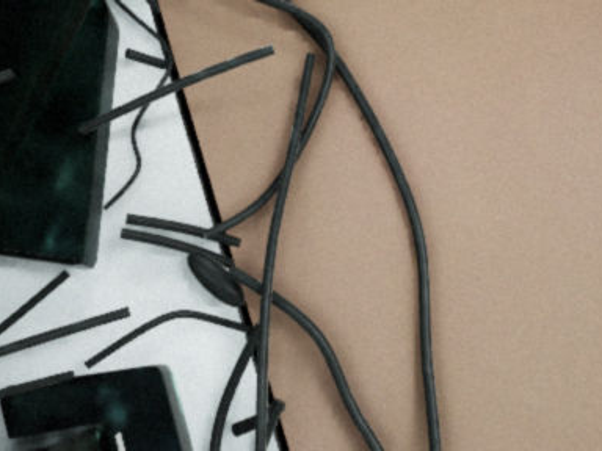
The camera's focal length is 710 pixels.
the depth at point (x=163, y=162)? Reply in plain English. Relative to the camera, point (x=163, y=162) sits at a depth of 41.3 cm.
Point (x=375, y=450) or point (x=242, y=309), farther from camera? Reply in plain English. Depth comparison of point (x=375, y=450) and point (x=242, y=309): the farther is point (x=242, y=309).
How far back from the lens is point (x=420, y=263)? Reply in plain English. Along the camera's viewing axis, point (x=420, y=263) is 39.4 cm out.
Determine the distance from point (x=58, y=343) to point (x=375, y=450). Reply in plain English. The straight-line distance between point (x=58, y=343) and point (x=375, y=450) is 18.2 cm.
the depth at point (x=306, y=202)? Reply in plain English. The camera sees point (x=306, y=202) at a depth of 40.6 cm.
Length of the straight line joining point (x=242, y=309) and point (x=163, y=162)? Reply in plain English. Point (x=242, y=309) and point (x=163, y=162) are 9.9 cm apart.
